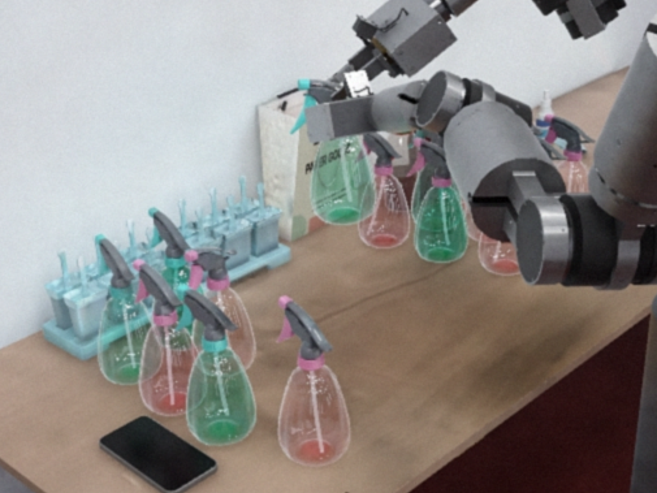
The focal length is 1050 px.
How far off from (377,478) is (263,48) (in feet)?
2.628

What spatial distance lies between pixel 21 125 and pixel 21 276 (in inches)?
8.94

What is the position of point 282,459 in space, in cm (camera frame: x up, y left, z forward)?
(-26.0, 5.6, 128.0)

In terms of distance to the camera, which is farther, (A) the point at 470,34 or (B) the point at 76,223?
(A) the point at 470,34

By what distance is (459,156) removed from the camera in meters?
0.981

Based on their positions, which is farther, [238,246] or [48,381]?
[238,246]

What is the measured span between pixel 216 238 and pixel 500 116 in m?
0.730

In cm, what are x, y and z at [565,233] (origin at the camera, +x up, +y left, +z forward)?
(1.0, -19.0, 85.1)

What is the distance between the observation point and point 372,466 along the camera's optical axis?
49.75 inches

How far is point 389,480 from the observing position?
123.9cm

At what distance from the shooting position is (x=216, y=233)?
5.414ft

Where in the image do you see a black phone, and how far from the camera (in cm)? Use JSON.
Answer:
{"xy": [169, 457], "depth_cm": 127.4}

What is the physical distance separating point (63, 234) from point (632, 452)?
4.952 ft

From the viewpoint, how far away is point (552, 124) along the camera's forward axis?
1763 millimetres

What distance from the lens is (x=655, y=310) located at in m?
1.223

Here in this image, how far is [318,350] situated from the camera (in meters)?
1.217

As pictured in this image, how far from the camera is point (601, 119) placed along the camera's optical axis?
230.7cm

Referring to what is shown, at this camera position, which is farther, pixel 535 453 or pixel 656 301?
pixel 535 453

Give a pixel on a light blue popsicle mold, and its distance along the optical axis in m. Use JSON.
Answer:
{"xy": [273, 256], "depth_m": 1.720}

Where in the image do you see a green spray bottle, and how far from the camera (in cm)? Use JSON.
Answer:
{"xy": [442, 213], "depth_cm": 168.4}
